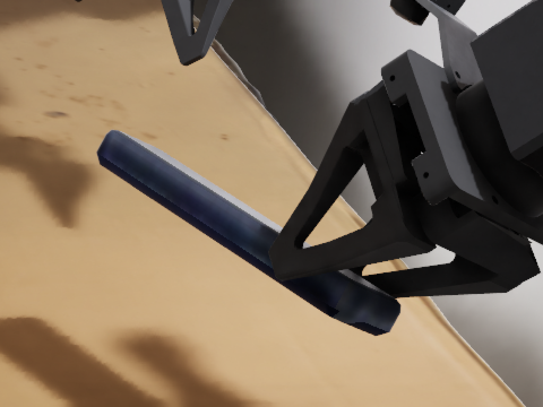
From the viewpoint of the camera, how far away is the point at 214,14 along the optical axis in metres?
1.11

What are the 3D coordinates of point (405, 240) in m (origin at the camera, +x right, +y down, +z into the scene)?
(0.050, 0.014, 0.851)

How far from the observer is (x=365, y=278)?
92.9 centimetres

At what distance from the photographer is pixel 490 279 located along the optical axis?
89.5 centimetres

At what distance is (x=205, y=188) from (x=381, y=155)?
111 mm

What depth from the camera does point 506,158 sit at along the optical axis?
0.85 meters

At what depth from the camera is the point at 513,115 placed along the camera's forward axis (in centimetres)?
83.7

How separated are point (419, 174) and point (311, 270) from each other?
7.7 cm

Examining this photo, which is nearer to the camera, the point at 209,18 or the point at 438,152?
the point at 438,152

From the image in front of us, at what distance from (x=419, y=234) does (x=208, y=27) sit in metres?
0.28

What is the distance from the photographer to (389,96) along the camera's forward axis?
2.816 feet

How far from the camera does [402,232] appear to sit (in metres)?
0.85

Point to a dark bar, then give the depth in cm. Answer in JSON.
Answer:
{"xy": [238, 230], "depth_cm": 93.0}

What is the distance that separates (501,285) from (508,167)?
0.218 ft

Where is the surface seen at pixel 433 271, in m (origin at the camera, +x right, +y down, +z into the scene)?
(0.065, 0.028, 0.911)

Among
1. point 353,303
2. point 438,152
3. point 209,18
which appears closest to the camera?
point 438,152

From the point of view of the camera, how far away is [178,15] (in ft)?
3.71

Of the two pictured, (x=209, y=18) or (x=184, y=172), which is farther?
(x=209, y=18)
